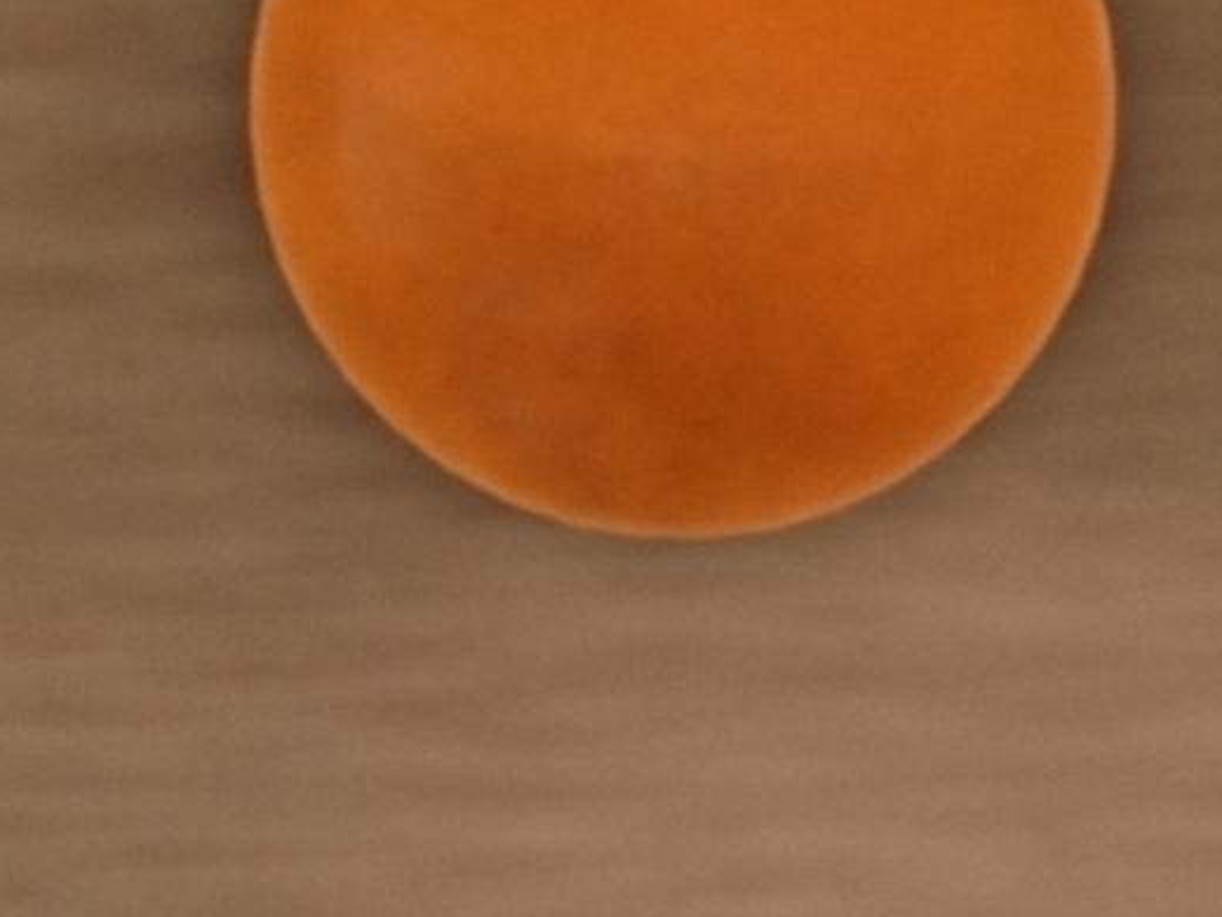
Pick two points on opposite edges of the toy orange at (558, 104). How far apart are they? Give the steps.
True size: about 4.6 cm
Opposite edges: (252, 104), (1113, 104)
Size in pixels = 1113 - 252 = 861 px
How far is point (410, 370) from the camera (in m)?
0.117
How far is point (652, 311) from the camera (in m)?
0.110
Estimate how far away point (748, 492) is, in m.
0.119
